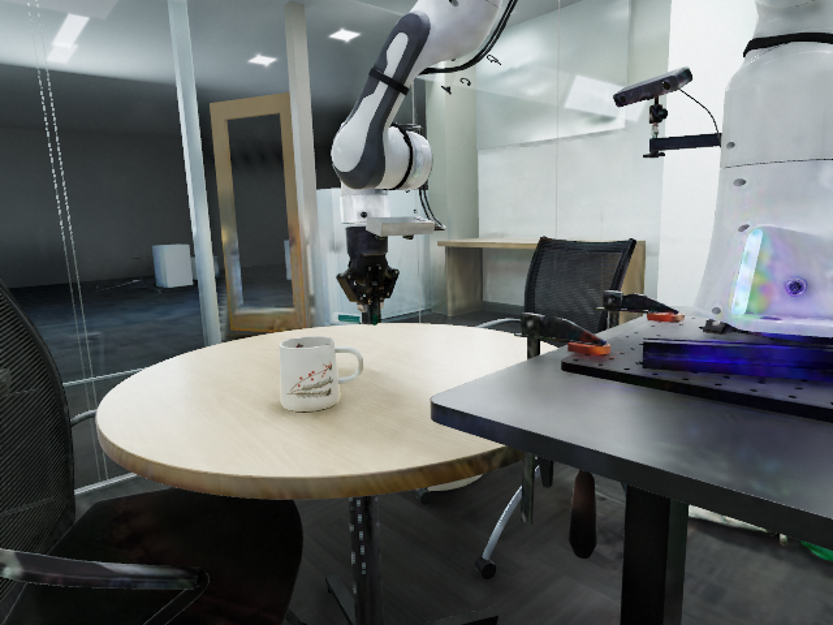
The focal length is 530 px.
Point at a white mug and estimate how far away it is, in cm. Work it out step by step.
Pixel: (316, 384)
Endpoints: (279, 375), (361, 373)
Size in pixels = √((361 - 279)² + (375 - 373)²) = 82 px
Real size ≈ 13.2 cm
Depth = focal length · real size / size in pixels = 530 · 13.2 / 82 = 85.3 cm
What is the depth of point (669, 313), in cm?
69.2
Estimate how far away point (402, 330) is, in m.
1.44
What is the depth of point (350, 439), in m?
0.74
